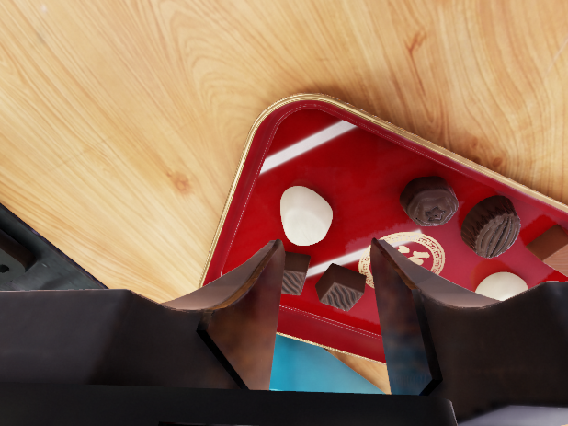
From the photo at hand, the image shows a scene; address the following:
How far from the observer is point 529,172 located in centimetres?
16.0

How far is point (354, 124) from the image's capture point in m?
0.151

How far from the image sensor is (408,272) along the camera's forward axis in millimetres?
97

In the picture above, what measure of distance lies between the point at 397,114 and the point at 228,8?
0.296ft

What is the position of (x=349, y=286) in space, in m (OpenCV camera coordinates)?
(0.043, 0.048, 0.196)

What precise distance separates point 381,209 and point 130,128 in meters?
0.146

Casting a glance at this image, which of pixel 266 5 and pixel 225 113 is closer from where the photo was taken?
pixel 266 5

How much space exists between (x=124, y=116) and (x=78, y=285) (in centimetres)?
15.3

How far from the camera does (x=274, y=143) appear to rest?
0.161 metres

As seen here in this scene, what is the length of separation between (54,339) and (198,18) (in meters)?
0.140

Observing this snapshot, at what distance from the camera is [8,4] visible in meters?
0.142

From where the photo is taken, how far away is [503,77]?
0.447 feet

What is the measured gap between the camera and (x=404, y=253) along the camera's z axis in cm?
19.4

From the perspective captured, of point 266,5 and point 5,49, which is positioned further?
point 5,49

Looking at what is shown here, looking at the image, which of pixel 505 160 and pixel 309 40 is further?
pixel 505 160

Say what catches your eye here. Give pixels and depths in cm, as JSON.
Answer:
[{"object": "dark oval chocolate", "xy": [496, 224], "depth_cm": 15.8}, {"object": "dark round chocolate", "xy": [422, 201], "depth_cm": 15.5}, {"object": "white chocolate", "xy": [298, 223], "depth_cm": 16.5}, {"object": "dark square chocolate", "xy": [340, 293], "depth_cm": 20.0}]

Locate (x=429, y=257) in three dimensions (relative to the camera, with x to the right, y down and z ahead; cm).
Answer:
(9.6, 2.9, 19.4)

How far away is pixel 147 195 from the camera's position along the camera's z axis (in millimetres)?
193
